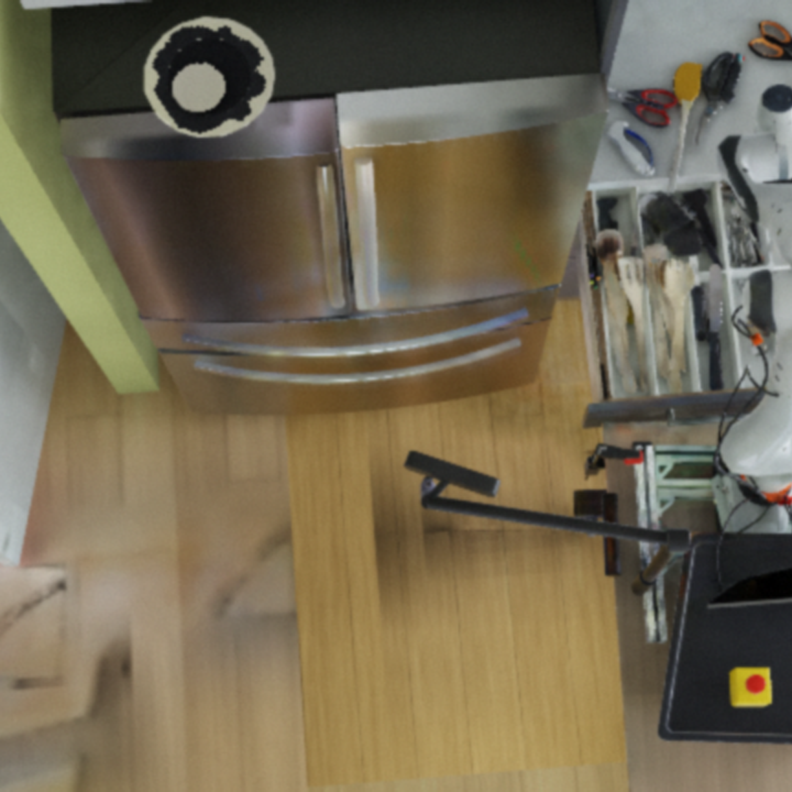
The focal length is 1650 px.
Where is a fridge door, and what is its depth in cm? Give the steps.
Position in the image: (417, 187)
Edges: (346, 202), (588, 183)
Size in the image = sqrt((588 - 346)^2 + (202 - 183)^2) = 243 px
True size ≈ 44.5 cm
Depth = focal length * true size / size in the image = 1650 * 44.5 / 243 = 302.2 cm
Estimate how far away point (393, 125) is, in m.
2.700
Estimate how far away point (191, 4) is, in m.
2.762
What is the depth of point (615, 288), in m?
3.623
